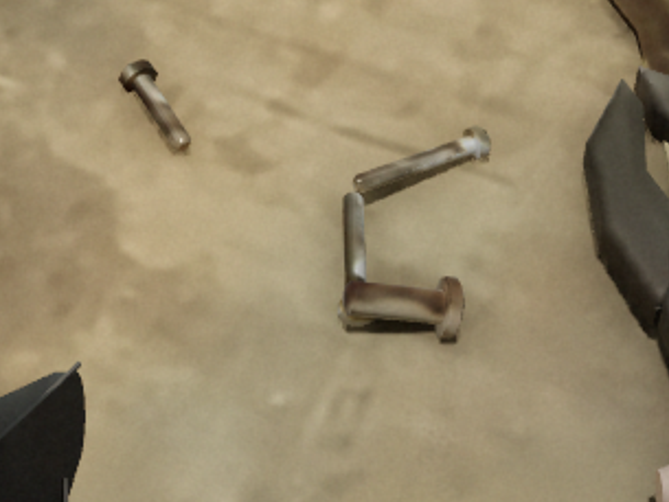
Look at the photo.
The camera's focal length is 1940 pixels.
**Tell me how far into the scene the point at (499, 27) sits, measured from the camera. Use mm. Tell me briefly.**
It's roughly 430 millimetres from the lens.

**The point at (277, 99) — depth (mm)? Tell me briefly.**
Depth: 418 millimetres.

**From this vantage point, how far off is the point at (88, 132) (mm)? Tell me briefly.**
The camera is 412 millimetres from the point at (88, 132).

**Tell me the distance between the point at (303, 18) and the point at (499, 27). Use mm. Tell me briefly.**
Looks like 43 millimetres.

**Let me check the distance from the point at (608, 452) to the point at (314, 264). Use mm. Tell me briefly.**
That's roughly 71 millimetres.

**Taking depth into account, what's the distance between the point at (277, 99) and the point at (88, 132) (mm)? Tell me briefly.**
roughly 40 millimetres

**What's the depth to the point at (303, 18) (mm)? Tell me briefly.**
Depth: 429 millimetres.

